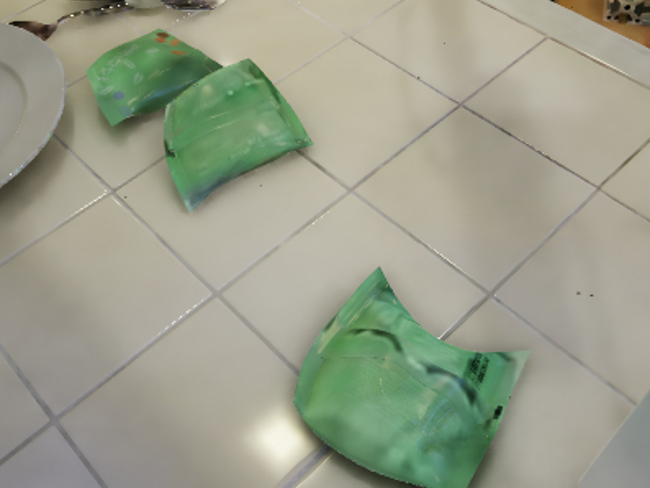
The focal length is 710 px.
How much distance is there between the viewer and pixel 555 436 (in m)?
0.366

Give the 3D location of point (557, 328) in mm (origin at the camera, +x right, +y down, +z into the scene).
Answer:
(129, 47, 401)

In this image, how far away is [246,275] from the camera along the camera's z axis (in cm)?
42.5

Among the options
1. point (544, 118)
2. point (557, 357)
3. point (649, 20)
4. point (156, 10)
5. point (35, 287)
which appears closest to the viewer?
point (557, 357)

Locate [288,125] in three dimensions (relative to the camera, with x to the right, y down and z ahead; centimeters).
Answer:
(-2.4, -8.0, 47.7)

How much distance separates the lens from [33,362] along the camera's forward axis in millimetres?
393

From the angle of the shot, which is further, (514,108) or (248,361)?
(514,108)

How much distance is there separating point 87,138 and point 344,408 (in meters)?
0.275

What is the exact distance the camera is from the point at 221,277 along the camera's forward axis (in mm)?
424

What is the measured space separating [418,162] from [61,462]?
0.281 m

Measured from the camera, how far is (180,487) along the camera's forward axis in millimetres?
353

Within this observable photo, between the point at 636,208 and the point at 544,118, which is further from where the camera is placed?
the point at 544,118

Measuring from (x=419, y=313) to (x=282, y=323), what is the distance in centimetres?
7.8

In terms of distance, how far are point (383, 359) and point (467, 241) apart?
11.1 centimetres

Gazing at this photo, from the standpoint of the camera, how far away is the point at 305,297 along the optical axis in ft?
1.362

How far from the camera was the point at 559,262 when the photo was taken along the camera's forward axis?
426mm

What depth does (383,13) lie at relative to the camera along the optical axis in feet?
1.868
